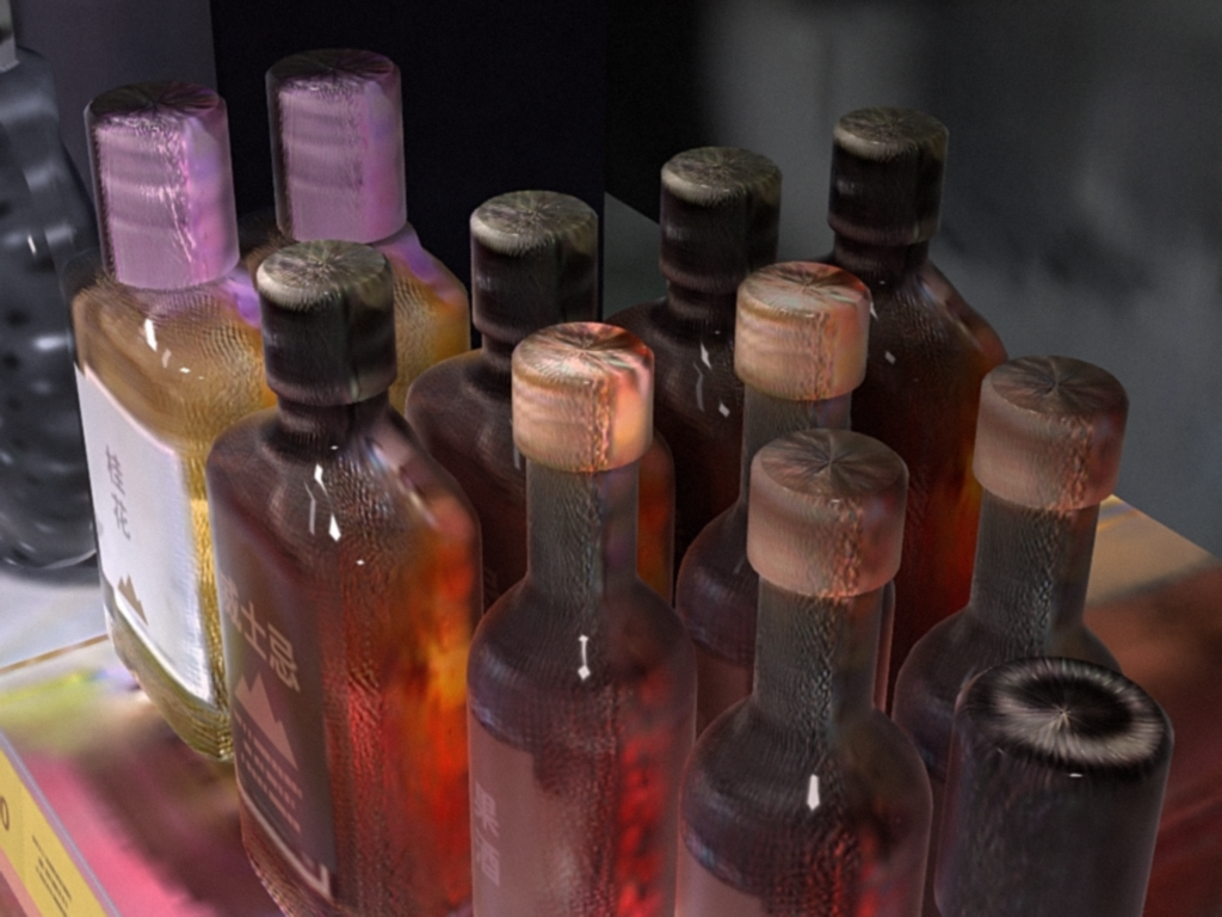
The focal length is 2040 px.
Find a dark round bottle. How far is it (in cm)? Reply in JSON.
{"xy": [1044, 757], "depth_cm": 25.4}
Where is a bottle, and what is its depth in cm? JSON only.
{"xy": [820, 785], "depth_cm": 36.4}
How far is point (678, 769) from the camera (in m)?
0.418
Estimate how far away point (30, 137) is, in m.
0.567
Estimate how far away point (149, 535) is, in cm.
52.2
